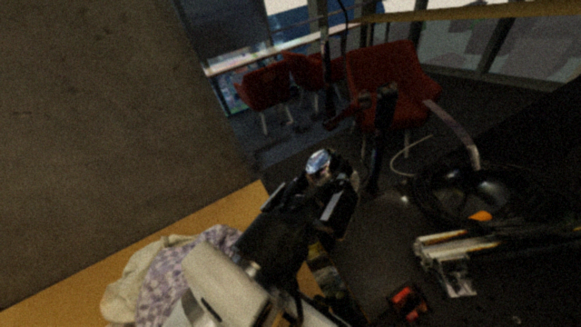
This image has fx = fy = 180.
Estimate depth: the spot at pixel x=542, y=126. Use millimeters. Number only. -> 438
In this picture, how far from the camera is the chair located at x=260, y=84? Use millimeters. Number only. -> 1766
Tell me the distance between the camera and the spot at pixel x=121, y=243. Use millimeters. Number only. -> 527
From where the camera sits, does the spot at pixel x=65, y=187 lie nearer than the spot at pixel x=274, y=197? -> No.
camera distance: the spot at pixel x=267, y=322 less than the spot at pixel x=73, y=142? -> Yes.
